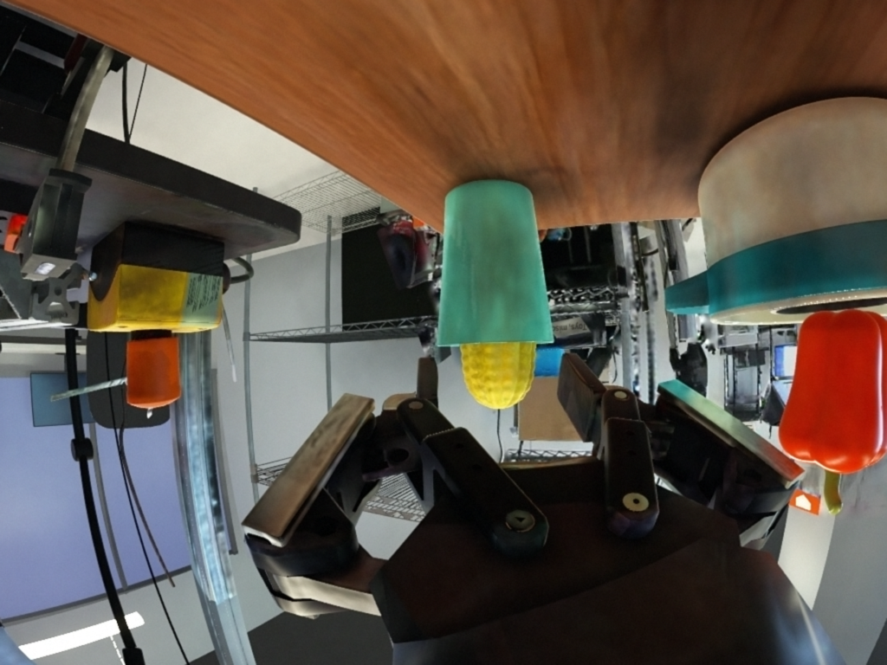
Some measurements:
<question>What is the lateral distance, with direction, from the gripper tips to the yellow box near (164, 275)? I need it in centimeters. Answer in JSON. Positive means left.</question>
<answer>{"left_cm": 18.0}</answer>
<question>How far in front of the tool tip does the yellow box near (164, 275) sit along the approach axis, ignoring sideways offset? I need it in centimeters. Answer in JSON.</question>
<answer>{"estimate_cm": 3.8}</answer>
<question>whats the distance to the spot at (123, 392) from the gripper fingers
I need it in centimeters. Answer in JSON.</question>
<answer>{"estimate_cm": 31.8}</answer>
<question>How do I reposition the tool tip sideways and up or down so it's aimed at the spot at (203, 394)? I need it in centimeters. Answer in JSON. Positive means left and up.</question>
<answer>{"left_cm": 23.2, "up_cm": -8.3}</answer>
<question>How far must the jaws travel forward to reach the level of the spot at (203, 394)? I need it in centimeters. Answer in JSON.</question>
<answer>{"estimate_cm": 12.6}</answer>
